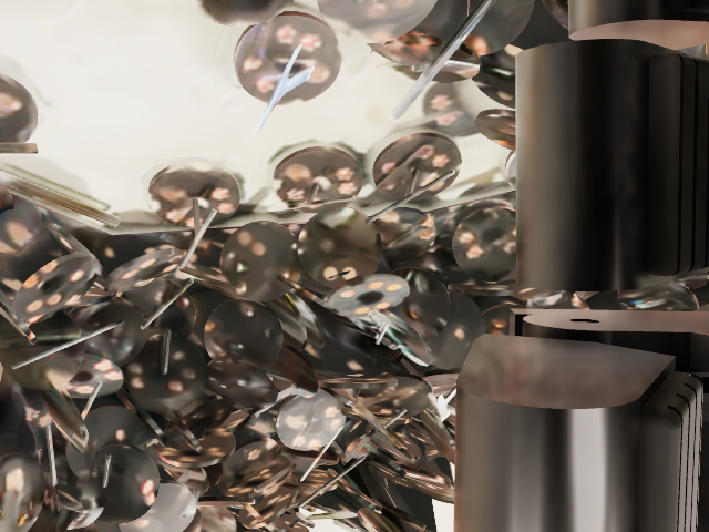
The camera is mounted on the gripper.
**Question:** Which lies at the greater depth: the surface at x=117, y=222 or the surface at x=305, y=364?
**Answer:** surface at x=305, y=364

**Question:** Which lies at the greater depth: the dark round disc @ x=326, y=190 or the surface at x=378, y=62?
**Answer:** dark round disc @ x=326, y=190

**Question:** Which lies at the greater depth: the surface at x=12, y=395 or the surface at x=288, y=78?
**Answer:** surface at x=12, y=395

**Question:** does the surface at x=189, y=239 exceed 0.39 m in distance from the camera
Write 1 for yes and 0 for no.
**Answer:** 0

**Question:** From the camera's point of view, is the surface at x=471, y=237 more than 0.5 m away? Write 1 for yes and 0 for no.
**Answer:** 0

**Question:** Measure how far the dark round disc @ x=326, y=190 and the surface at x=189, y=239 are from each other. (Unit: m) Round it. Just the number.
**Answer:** 0.05

